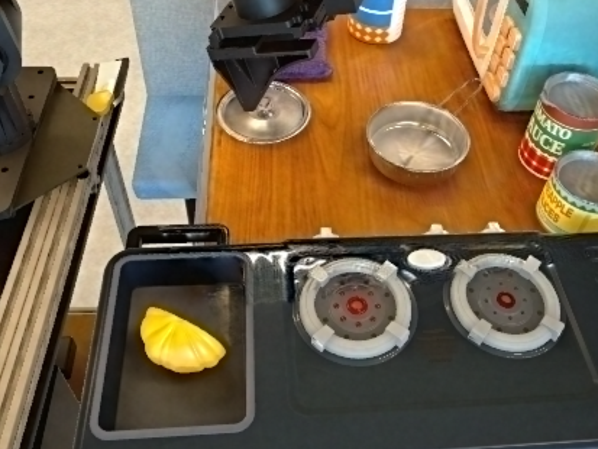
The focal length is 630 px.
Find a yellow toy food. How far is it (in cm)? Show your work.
Position in the image: (183, 354)
Edge pixels: (140, 326), (215, 364)
Size in the image = √((215 - 140)² + (364 - 326)²) = 84 px
Real size ≈ 5.8 cm
Depth = focal length × real size / size in the image = 630 × 5.8 / 84 = 43.5 cm
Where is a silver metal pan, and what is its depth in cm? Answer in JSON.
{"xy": [416, 154], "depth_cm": 62.4}
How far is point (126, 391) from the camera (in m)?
0.442
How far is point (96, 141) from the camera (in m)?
0.612
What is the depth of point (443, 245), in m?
0.499
